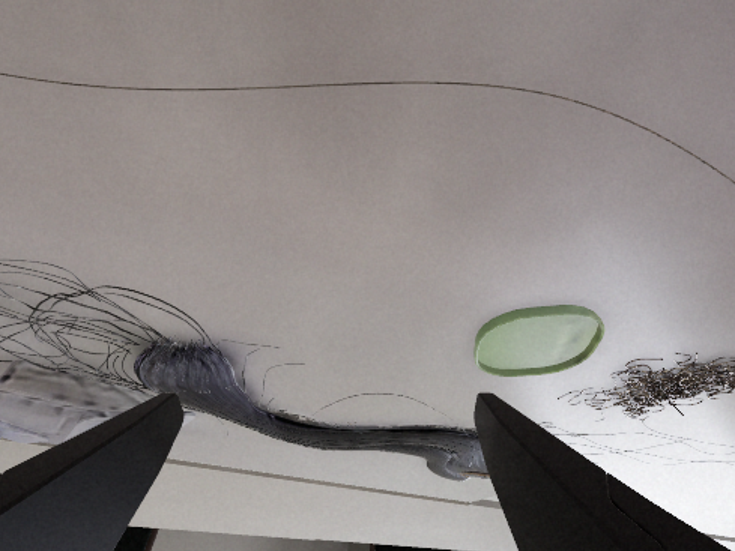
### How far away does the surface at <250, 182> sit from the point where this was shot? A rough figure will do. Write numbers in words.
Five inches.

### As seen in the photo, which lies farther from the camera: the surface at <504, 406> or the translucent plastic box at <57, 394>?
The translucent plastic box at <57, 394>.

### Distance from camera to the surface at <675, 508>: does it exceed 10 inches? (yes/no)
Yes.

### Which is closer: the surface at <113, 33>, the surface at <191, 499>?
The surface at <113, 33>.

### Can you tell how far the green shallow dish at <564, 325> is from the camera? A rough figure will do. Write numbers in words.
Seven inches.

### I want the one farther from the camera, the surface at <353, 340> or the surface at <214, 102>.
The surface at <353, 340>.

